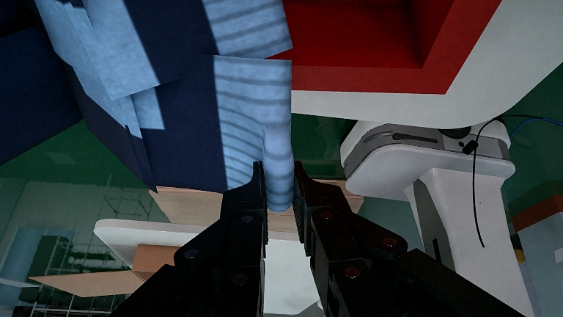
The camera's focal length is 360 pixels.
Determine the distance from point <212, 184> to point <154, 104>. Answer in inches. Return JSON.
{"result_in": 2.1}
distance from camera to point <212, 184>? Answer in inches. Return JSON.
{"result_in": 7.6}
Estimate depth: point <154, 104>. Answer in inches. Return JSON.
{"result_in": 6.5}
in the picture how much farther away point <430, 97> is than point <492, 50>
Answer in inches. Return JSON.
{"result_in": 1.9}
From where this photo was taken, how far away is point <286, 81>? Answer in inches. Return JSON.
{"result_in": 5.7}
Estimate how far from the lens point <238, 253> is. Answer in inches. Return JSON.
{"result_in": 3.9}
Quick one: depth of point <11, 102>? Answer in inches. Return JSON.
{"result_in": 7.6}
